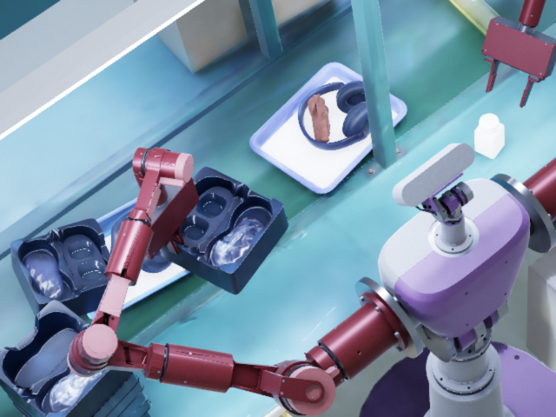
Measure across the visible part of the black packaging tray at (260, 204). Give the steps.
Physical span: about 21.2 cm
Edges: (202, 278), (248, 187)
Apparent span = sqrt((248 - 202)^2 + (278 - 187)^2) = 102 px
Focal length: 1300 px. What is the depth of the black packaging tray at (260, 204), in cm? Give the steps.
Distance = focal length * physical span / apparent span = 1300 * 21.2 / 102 = 270.2 cm
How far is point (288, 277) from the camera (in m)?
2.96
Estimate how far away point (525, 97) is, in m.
2.94
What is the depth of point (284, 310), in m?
2.92
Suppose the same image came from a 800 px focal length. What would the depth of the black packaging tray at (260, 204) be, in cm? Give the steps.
Distance = focal length * physical span / apparent span = 800 * 21.2 / 102 = 166.3 cm
